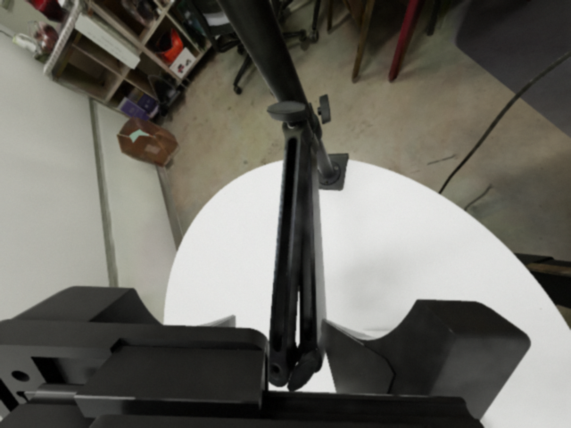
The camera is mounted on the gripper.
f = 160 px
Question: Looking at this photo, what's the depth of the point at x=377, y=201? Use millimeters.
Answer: The depth is 341 millimeters.

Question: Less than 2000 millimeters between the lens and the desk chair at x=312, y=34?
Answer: Yes.

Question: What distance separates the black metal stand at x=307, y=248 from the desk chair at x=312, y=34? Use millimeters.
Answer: Roughly 1715 millimeters.

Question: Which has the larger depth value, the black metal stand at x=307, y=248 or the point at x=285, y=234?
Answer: The black metal stand at x=307, y=248 is the more distant one.

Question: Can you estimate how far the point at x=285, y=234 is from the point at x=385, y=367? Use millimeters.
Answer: Estimated: 114 millimeters.

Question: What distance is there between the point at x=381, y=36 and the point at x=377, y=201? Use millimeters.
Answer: Best guess: 1390 millimeters.

